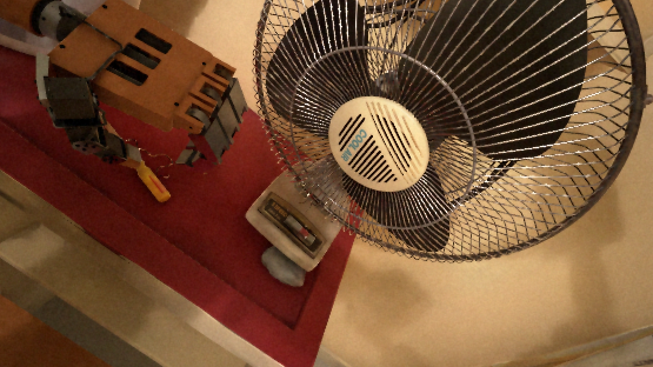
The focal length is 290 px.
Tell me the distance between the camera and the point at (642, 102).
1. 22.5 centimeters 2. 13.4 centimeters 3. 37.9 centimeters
1
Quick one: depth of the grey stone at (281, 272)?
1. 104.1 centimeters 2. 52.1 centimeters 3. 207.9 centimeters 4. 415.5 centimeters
2
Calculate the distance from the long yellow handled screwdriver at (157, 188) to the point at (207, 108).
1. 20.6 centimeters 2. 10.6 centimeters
1
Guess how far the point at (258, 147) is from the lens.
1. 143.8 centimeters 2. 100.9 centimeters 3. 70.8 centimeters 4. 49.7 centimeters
3
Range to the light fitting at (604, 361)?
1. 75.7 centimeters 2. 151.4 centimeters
1
